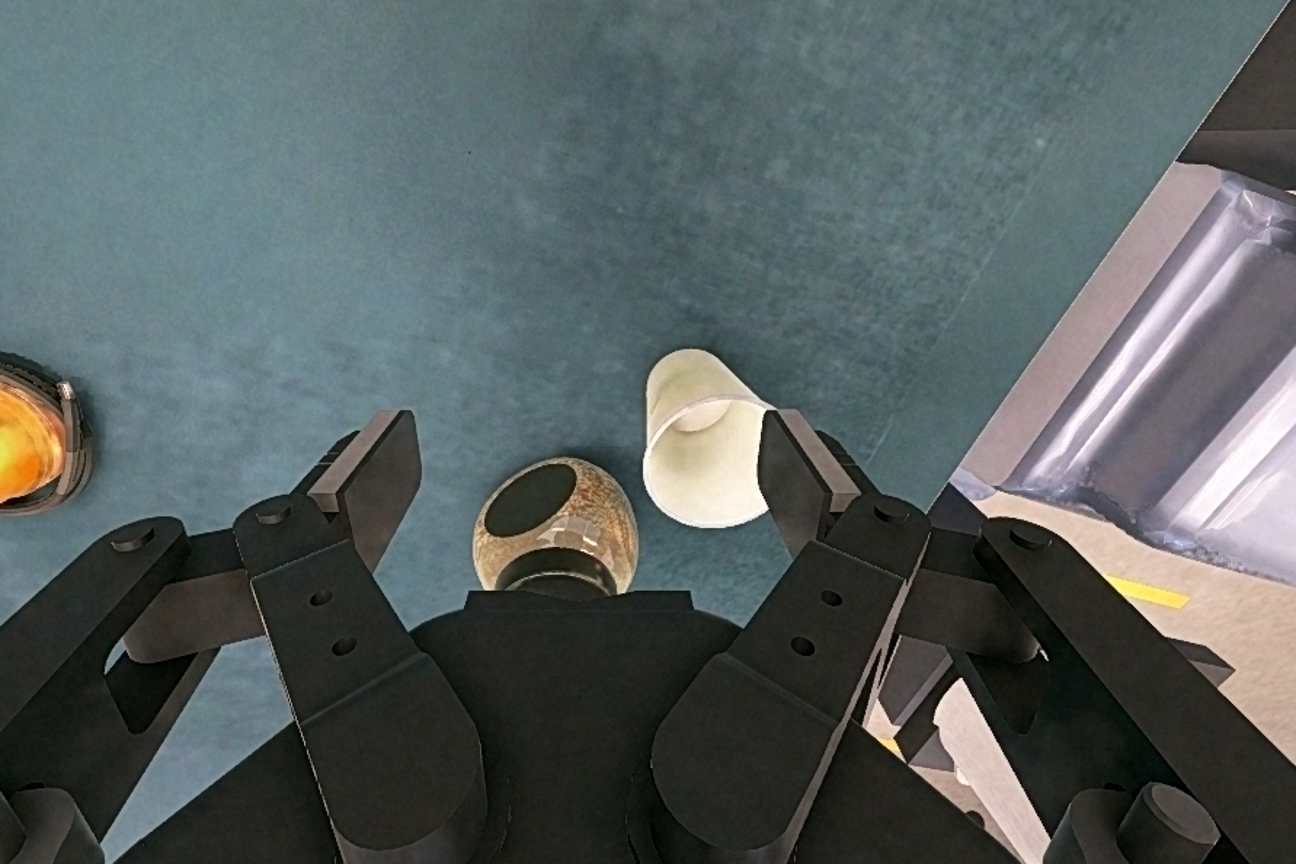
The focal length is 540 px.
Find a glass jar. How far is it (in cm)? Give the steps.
Position in the image: (552, 489)
Opposite edges: (475, 522), (637, 526)
Span in the image = √((637 - 475)² + (526 - 522)²) = 162 px
Actual span ≈ 9.2 cm
Distance from the camera = focal length × actual span / span in the image = 540 × 9.2 / 162 = 30.7 cm
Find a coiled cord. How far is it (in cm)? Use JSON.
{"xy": [77, 466], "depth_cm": 32.0}
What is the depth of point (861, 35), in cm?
25.8
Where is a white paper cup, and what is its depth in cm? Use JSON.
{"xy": [713, 408], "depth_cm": 32.9}
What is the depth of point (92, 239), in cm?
28.0
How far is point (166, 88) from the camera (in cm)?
25.4
